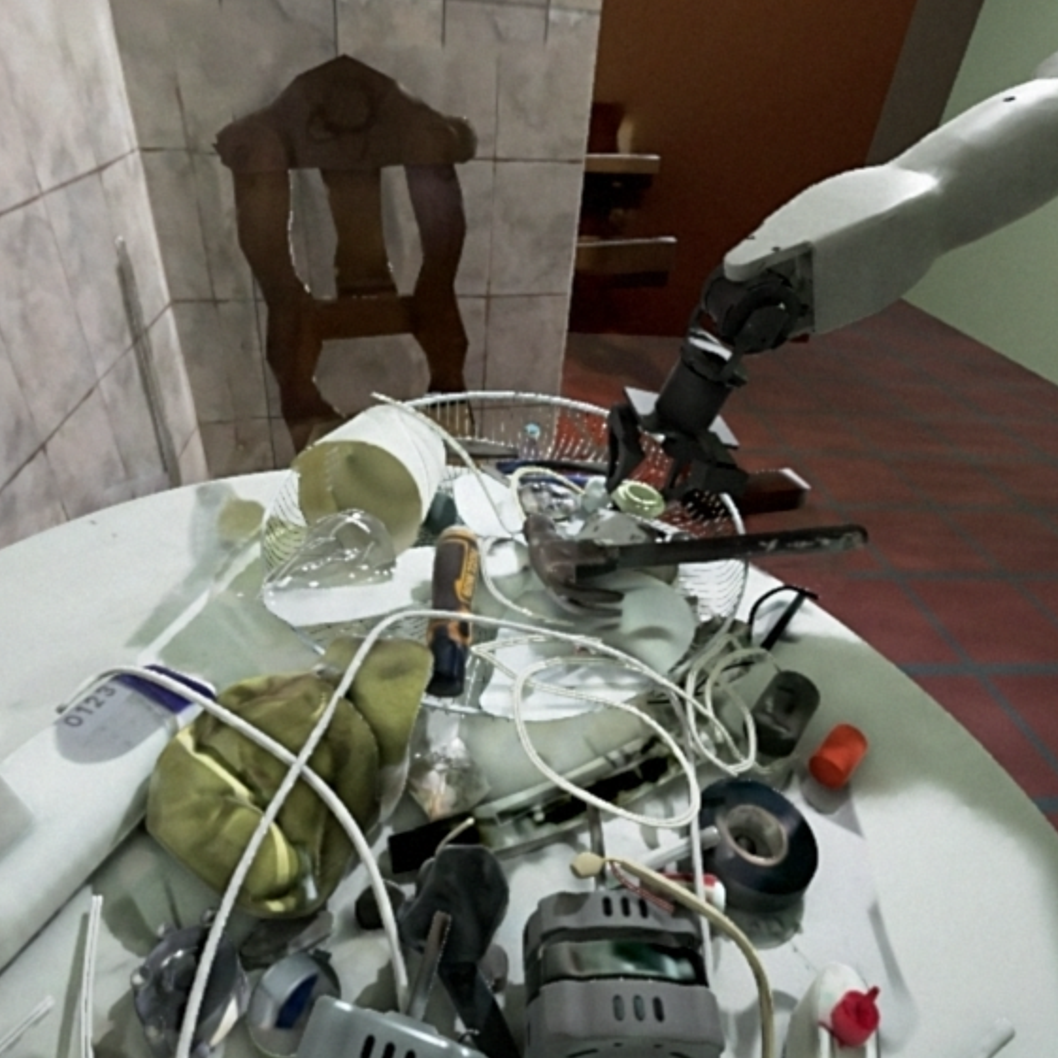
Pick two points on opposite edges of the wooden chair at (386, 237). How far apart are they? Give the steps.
Actual size ≈ 41.6 cm
Edges: (253, 271), (465, 218)
Size in the image = √((465 − 253)² + (271 − 218)²) = 219 px
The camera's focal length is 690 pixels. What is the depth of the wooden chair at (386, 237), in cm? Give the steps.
Distance = focal length × actual size / size in the image = 690 × 41.6 / 219 = 131.1 cm
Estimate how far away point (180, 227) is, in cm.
144.2
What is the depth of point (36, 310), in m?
1.005
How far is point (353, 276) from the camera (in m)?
1.346
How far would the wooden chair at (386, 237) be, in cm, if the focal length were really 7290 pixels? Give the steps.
Distance = focal length × actual size / size in the image = 7290 × 41.6 / 219 = 1384.8 cm
